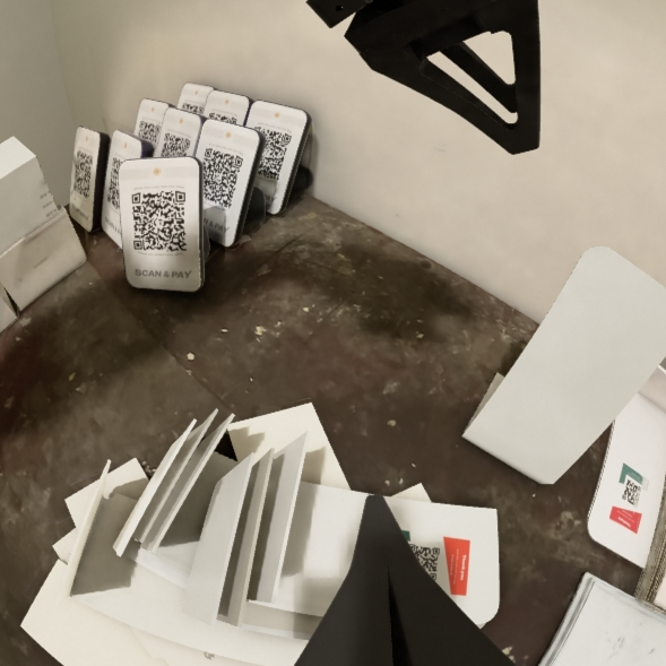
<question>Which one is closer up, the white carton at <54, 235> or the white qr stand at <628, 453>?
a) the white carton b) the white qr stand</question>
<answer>b)</answer>
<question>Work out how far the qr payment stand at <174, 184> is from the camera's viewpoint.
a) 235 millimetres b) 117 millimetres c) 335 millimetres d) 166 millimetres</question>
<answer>c)</answer>
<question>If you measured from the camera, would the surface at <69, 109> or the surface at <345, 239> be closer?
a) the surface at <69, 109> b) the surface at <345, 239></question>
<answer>b)</answer>
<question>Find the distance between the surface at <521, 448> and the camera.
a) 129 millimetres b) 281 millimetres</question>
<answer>b)</answer>
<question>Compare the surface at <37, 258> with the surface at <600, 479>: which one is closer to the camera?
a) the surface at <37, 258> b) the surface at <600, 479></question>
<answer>b)</answer>
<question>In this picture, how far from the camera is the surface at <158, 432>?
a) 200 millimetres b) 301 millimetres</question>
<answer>b)</answer>
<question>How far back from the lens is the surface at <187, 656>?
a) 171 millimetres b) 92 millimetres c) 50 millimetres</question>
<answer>a)</answer>
